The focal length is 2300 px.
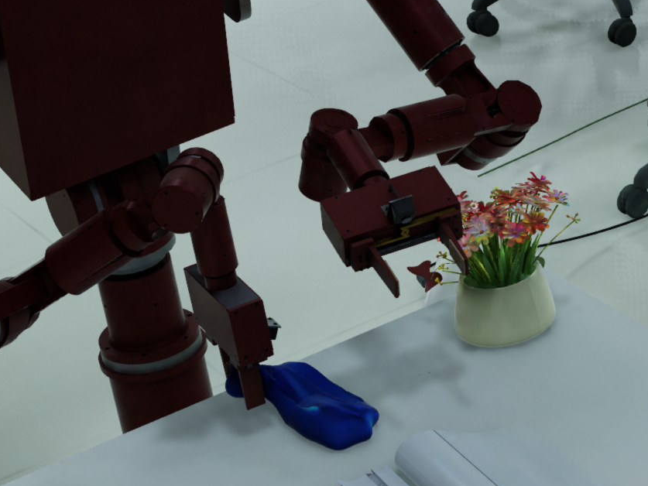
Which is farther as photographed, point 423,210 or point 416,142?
point 416,142

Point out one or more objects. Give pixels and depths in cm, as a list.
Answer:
- cream flower pot (497, 291): 273.0 cm
- blue cloth (335, 426): 260.4 cm

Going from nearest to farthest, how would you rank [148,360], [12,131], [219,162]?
[219,162] → [12,131] → [148,360]

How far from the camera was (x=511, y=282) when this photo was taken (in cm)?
274.7

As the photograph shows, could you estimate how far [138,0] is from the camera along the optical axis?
8.911 ft

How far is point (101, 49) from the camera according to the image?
2.722 m

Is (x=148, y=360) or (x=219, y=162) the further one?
(x=148, y=360)

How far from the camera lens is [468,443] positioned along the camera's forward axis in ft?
8.331

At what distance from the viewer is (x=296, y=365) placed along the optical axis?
271.8cm

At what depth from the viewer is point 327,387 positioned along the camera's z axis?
269.4 centimetres

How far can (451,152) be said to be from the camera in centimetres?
295.3

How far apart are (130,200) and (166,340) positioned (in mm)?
431

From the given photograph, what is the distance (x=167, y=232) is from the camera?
2940mm

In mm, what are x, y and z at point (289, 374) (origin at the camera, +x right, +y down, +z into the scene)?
(-40, 154, 2696)

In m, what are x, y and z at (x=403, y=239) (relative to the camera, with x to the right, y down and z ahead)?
(0.090, -0.004, 2.588)

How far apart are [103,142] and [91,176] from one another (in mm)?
47

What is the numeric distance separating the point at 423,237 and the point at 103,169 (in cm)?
44.8

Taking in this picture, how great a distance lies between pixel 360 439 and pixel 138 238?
339 mm
